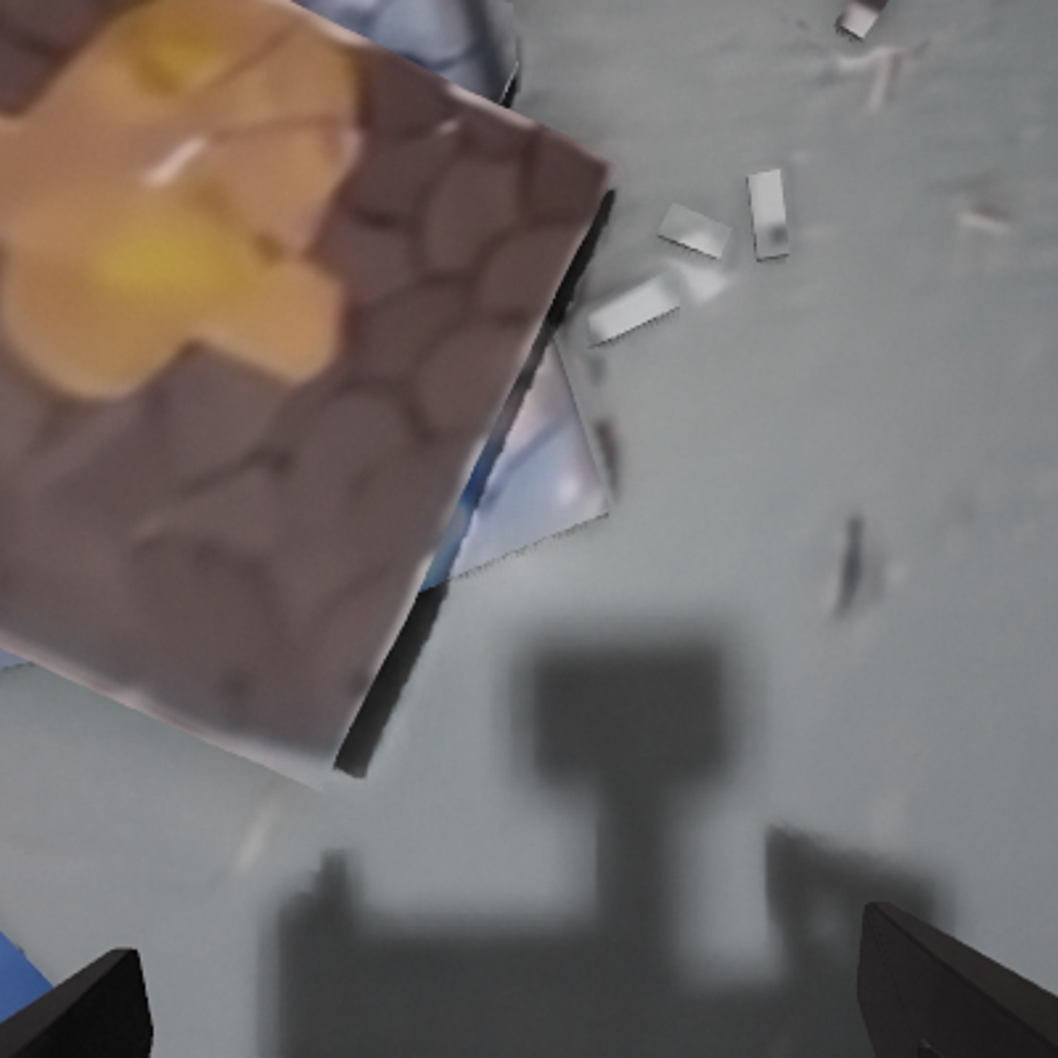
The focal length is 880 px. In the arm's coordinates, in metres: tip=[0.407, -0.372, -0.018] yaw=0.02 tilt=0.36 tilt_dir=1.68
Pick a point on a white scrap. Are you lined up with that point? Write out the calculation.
White scrap: pixel (646, 300)
Going straight down, the gripper lands at: (515, 804)
Offset right in the picture ≈ 0.033 m
Offset up in the picture ≈ 0.106 m
Picture right, in the arm's axes = (cos(yaw), sin(yaw)) = (cos(0.02), sin(0.02)) = (1.000, 0.020)
Picture up, in the arm's axes = (-sin(yaw), cos(yaw)) = (-0.020, 1.000)
Move = offset right × picture right + offset up × picture up = 0.033 × (1.000, 0.020) + 0.106 × (-0.020, 1.000) = (0.031, 0.107) m
Goal = tip + move = (0.407, -0.372) + (0.031, 0.107) = (0.438, -0.265) m
Length of the move = √(0.031² + 0.107²) = 0.111 m
Lined up (within 0.02 m)? 0.111 ≥ 0.02, so no
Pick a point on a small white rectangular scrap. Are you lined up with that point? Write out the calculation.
Small white rectangular scrap: pixel (768, 207)
Going straight down, the gripper lands at: (515, 804)
Offset right in the picture ≈ 0.060 m
Offset up in the picture ≈ 0.125 m
Picture right, in the arm's axes = (cos(yaw), sin(yaw)) = (cos(0.02), sin(0.02)) = (1.000, 0.020)
Picture up, in the arm's axes = (-sin(yaw), cos(yaw)) = (-0.020, 1.000)
Move = offset right × picture right + offset up × picture up = 0.060 × (1.000, 0.020) + 0.125 × (-0.020, 1.000) = (0.057, 0.126) m
Goal = tip + move = (0.407, -0.372) + (0.057, 0.126) = (0.464, -0.246) m
Length of the move = √(0.057² + 0.126²) = 0.138 m
Lined up (within 0.02 m)? 0.138 ≥ 0.02, so no
